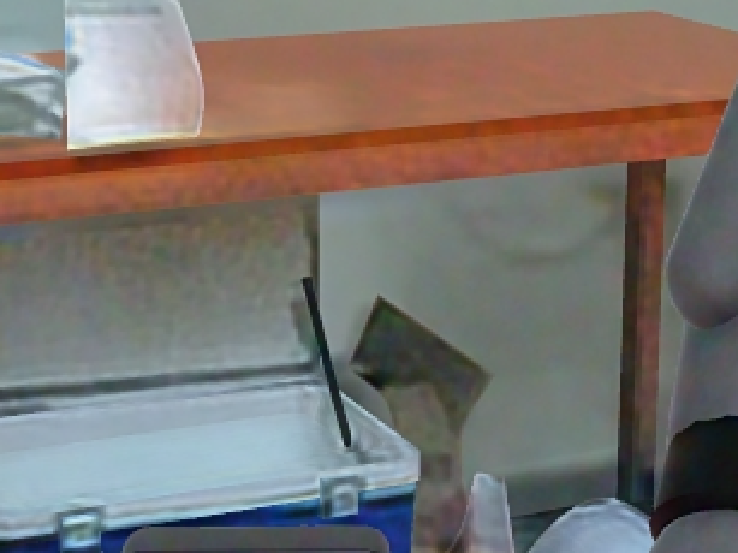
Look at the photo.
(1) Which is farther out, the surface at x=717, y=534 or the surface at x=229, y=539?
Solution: surface at x=717, y=534
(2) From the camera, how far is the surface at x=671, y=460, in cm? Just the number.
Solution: 50.1
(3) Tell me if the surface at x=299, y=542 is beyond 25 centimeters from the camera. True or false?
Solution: True
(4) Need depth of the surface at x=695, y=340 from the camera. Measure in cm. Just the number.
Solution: 51.3
